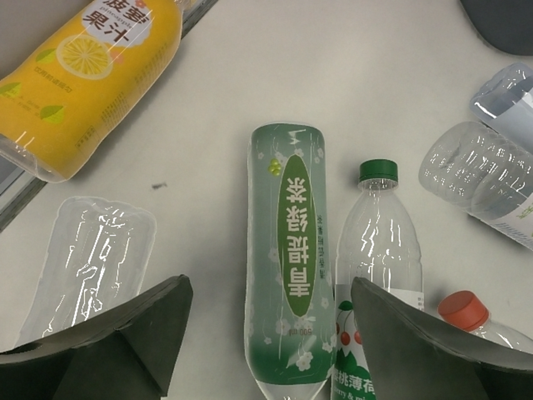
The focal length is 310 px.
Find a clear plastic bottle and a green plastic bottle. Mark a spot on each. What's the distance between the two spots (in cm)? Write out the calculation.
Clear plastic bottle: pixel (477, 158), depth ≈ 24.3 cm
Green plastic bottle: pixel (276, 328), depth ≈ 19.4 cm
Offset across the image ≈ 19.5 cm
Depth offset = 24.3 − 19.4 = 4.9 cm
Distance = √(offset across the image² + depth offset²) = √(19.5² + 4.9²) = 20.1 cm
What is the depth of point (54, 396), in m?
0.065
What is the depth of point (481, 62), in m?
0.362
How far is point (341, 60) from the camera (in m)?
0.328
